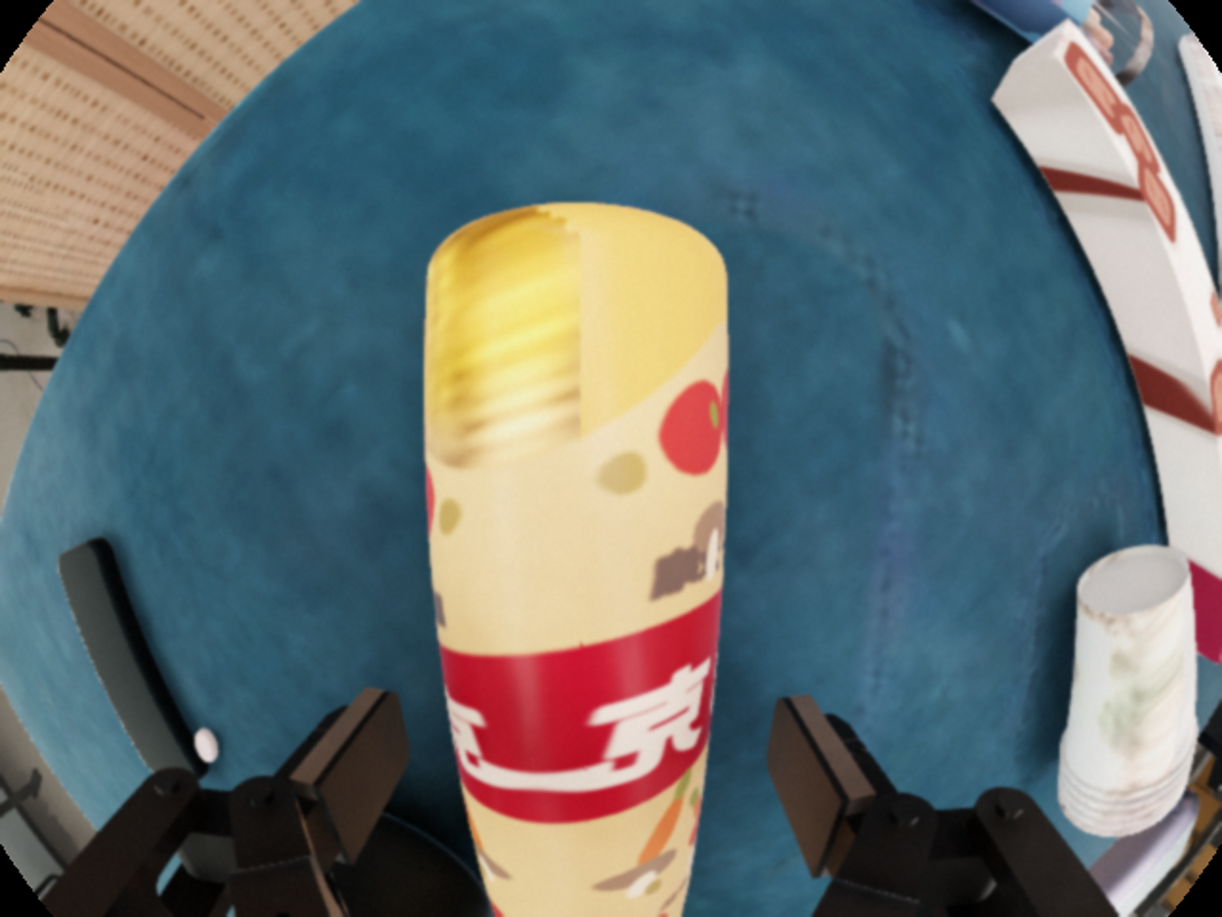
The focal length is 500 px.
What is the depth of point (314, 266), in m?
0.122
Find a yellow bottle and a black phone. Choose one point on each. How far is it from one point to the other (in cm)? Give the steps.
Yellow bottle: at (631, 453), depth ≈ 7.1 cm
Black phone: at (136, 682), depth ≈ 12.5 cm
Difference across the image ≈ 22.3 cm
Depth difference = 12.5 - 7.1 = 5.4 cm
Distance = √(difference across the image² + depth difference²) = √(22.3² + 5.4²) = 22.9 cm
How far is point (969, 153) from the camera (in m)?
0.119
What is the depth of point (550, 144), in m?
0.119
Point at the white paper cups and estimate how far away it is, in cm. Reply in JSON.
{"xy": [1129, 593], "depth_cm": 10.8}
